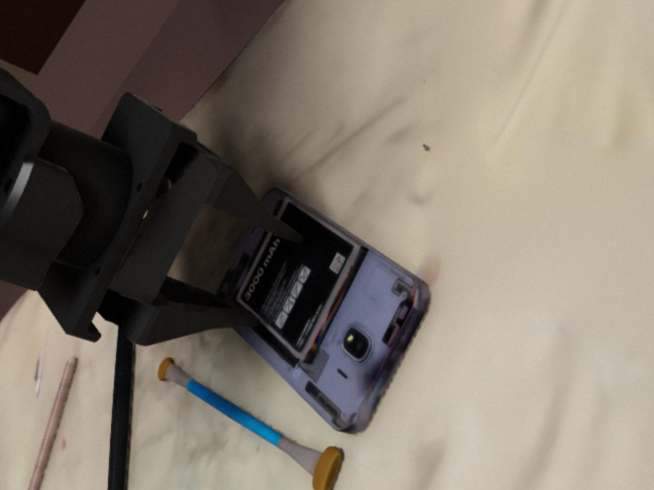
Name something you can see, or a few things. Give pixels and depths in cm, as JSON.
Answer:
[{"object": "blue handled brush", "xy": [321, 471], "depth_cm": 46.4}]

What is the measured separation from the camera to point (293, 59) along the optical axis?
0.612 m

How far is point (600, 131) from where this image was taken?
16.19 inches

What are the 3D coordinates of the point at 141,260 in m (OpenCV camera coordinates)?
(-0.079, 0.007, 0.441)

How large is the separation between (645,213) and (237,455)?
0.252m

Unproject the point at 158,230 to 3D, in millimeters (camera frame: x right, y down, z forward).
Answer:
(-72, -6, 441)

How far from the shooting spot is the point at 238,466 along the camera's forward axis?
528 millimetres

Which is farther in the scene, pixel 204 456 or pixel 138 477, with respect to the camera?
pixel 138 477

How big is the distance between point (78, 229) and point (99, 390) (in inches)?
10.58

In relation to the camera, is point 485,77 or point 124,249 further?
point 485,77

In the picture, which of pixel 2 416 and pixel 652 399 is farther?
pixel 2 416

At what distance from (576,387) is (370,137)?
0.642ft

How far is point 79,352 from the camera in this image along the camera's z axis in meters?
0.712

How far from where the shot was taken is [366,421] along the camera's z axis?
0.459 m

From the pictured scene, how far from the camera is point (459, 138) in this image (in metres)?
0.476

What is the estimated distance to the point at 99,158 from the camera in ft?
1.421

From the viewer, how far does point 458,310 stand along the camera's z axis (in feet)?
1.447

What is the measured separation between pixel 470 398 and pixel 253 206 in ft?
0.428
